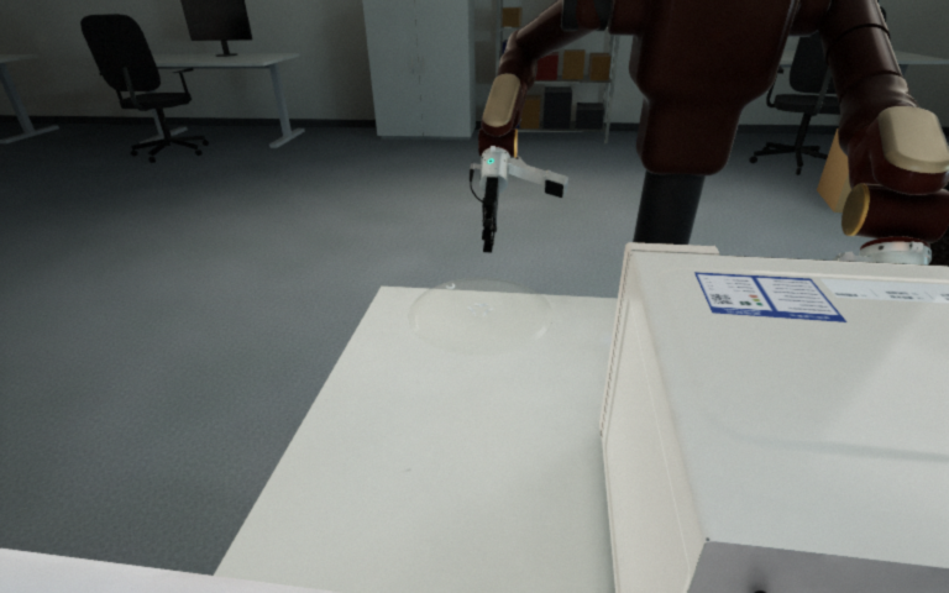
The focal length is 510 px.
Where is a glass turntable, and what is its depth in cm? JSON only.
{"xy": [483, 308], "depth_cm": 86.7}
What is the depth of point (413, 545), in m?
0.510
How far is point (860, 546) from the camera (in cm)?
22.7
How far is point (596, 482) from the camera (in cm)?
57.2
